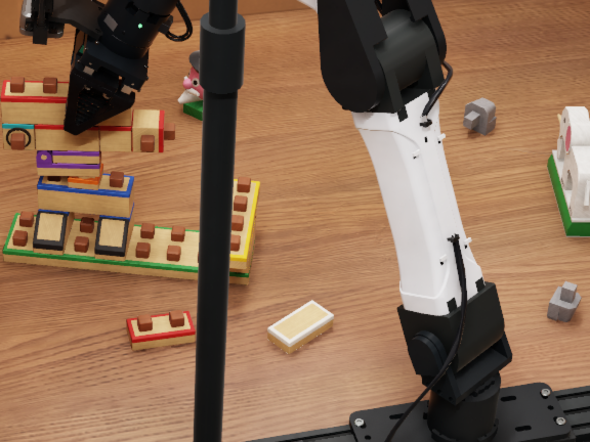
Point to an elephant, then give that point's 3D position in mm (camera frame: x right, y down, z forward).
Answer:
[569,175], at (298, -50, 1923)

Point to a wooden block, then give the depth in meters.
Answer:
[152, 135], 1.762 meters

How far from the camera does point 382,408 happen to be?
65.15 inches

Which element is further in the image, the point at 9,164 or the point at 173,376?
the point at 9,164

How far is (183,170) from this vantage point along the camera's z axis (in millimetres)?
1970

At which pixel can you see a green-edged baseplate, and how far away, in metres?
(175, 259), 1.819 metres

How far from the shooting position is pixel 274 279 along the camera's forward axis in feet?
6.010

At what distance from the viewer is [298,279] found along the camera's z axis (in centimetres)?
183.4

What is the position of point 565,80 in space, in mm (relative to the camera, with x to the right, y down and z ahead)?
(329, -171, 2150)

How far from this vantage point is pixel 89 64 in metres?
1.660

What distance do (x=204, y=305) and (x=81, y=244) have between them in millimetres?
444

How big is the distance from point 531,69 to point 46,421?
32.22 inches

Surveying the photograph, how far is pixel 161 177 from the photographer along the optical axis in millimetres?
1958

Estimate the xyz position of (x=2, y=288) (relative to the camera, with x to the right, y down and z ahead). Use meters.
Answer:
(-0.298, 0.068, 1.801)

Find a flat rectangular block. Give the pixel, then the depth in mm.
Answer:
(309,314), 1768 mm

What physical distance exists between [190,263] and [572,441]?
43.6 centimetres

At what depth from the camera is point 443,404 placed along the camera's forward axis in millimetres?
1599

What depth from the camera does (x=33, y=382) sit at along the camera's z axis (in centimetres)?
169.7

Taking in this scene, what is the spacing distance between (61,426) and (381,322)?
0.346m

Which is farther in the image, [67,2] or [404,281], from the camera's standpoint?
[67,2]

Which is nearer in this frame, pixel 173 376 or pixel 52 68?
pixel 173 376

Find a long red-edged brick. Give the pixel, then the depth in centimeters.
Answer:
[39,106], 173.7 centimeters
